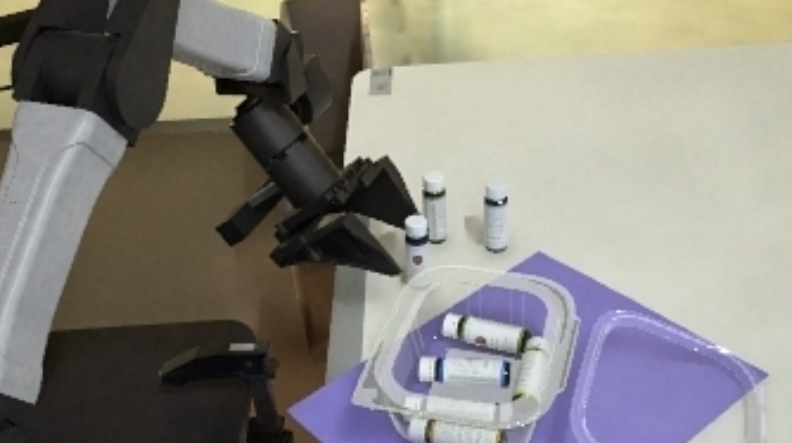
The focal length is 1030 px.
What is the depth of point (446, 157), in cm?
122.3
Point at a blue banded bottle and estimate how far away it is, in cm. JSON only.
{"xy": [454, 373], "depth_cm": 89.5}
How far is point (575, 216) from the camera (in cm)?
110.2
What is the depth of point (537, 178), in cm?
116.8
